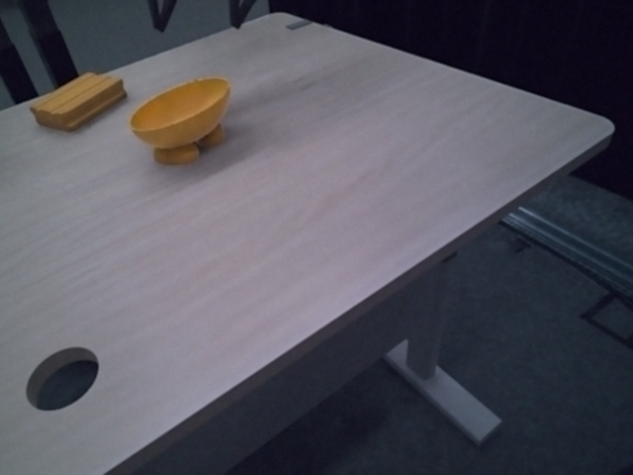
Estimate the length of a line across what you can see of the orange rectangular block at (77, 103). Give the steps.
Real span ~ 12.3 cm
Edge pixels: (39, 125), (121, 78)
Span in pixels = sqrt((121 - 39)**2 + (125 - 78)**2) = 95 px
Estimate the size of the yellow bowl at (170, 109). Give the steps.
Real span ~ 10.3 cm
Edge pixels: (144, 143), (229, 101)
Span in pixels = sqrt((229 - 144)**2 + (143 - 101)**2) = 95 px
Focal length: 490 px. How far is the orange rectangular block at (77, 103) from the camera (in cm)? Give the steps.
Distance = focal length * real span / span in pixels = 490 * 12.3 / 95 = 63.4 cm
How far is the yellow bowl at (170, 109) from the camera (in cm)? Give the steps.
Distance = focal length * real span / span in pixels = 490 * 10.3 / 95 = 53.1 cm
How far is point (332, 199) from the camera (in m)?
0.451
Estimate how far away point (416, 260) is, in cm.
38.0
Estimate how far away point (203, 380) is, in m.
0.324
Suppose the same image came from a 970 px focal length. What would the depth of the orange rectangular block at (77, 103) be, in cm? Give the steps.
Distance = focal length * real span / span in pixels = 970 * 12.3 / 95 = 125.6 cm
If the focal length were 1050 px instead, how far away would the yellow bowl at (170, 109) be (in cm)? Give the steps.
Distance = focal length * real span / span in pixels = 1050 * 10.3 / 95 = 113.8 cm
